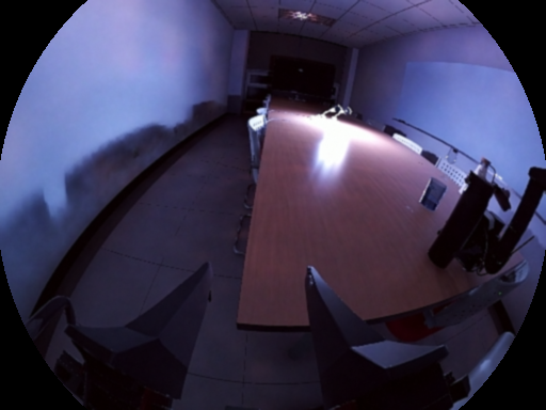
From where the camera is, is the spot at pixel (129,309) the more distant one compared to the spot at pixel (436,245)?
Yep.
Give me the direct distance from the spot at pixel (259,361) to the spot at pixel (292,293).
Around 74.8 cm, point to point.
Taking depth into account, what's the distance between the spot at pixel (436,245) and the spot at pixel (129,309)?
About 133.1 cm, straight-line.
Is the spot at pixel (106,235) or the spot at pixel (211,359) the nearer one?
That's the spot at pixel (211,359).
